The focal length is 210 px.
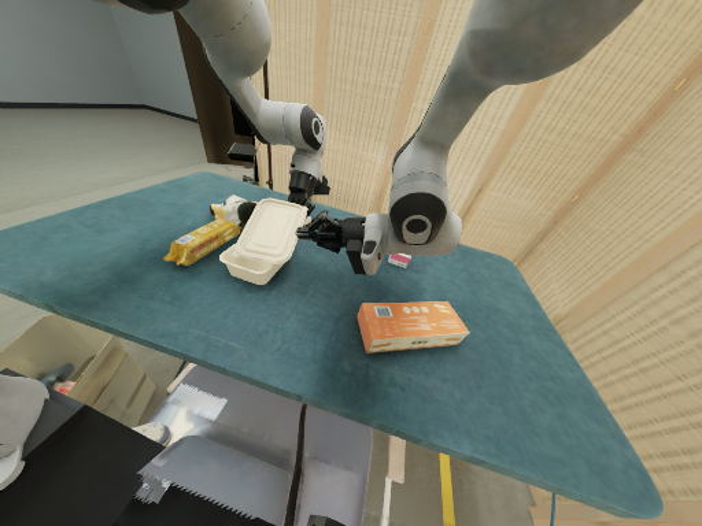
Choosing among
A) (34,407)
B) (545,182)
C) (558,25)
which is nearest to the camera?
(558,25)

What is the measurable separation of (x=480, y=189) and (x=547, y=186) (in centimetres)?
33.5

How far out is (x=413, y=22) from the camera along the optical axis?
34.64 inches

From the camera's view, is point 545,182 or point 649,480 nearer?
point 649,480

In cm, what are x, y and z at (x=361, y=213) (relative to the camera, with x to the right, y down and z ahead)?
(7.3, -35.4, 145.5)

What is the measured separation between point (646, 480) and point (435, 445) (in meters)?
0.36

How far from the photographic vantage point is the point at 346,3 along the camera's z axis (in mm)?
932

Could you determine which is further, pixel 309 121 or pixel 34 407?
pixel 309 121

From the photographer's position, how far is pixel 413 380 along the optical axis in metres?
0.40

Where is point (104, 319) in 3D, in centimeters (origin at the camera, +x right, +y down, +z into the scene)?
(-44.6, 10.3, 37.3)

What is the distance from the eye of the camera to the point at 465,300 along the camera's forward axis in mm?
602

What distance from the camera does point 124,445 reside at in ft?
1.20

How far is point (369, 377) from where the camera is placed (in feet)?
1.26

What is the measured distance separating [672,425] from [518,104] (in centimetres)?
112.3

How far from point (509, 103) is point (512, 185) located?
0.35m

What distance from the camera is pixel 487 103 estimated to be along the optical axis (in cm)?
87.1

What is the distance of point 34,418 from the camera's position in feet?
0.83
